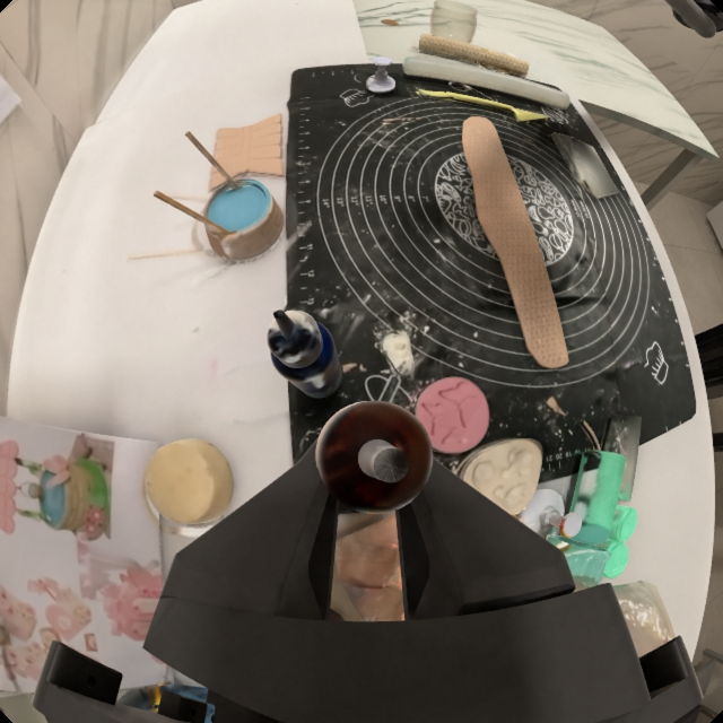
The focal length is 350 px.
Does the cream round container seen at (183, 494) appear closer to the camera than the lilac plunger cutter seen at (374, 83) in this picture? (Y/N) Y
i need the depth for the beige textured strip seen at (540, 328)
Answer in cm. It's 25.2 cm away.
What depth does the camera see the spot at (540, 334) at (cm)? It's about 25.0 cm away.
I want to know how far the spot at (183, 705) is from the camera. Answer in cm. 4.6 cm from the camera.
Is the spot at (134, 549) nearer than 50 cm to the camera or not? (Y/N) Y
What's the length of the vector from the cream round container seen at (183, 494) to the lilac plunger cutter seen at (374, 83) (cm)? About 44.9 cm apart.
